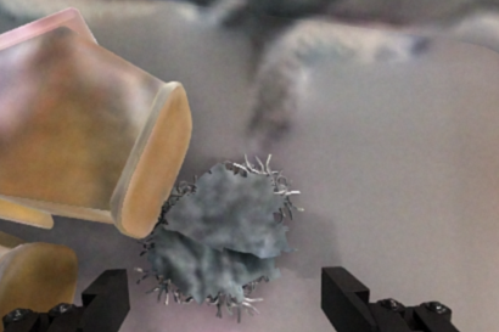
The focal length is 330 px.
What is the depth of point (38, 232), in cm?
13.7
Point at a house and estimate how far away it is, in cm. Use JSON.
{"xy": [66, 146], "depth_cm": 9.9}
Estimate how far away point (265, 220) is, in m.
0.127
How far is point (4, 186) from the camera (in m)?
0.097
